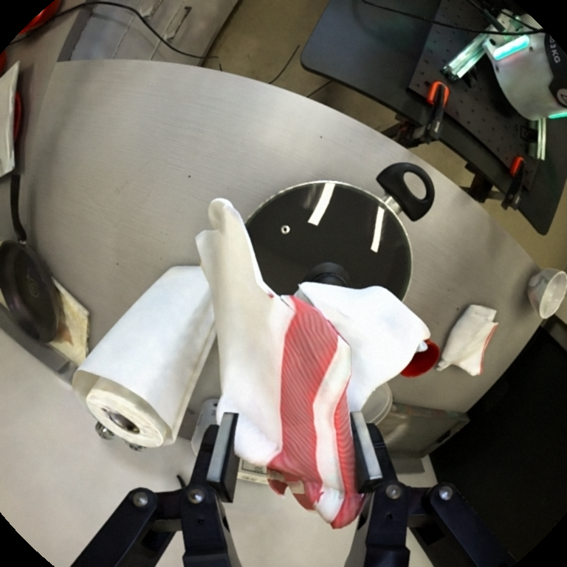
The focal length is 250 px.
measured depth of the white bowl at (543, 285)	361 mm
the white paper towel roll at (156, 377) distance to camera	216 mm
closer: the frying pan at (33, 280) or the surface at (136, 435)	The surface at (136, 435)
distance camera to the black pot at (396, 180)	264 mm
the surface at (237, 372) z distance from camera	107 mm
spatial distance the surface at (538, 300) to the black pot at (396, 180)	507 mm
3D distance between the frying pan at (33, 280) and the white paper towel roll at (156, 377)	631 mm
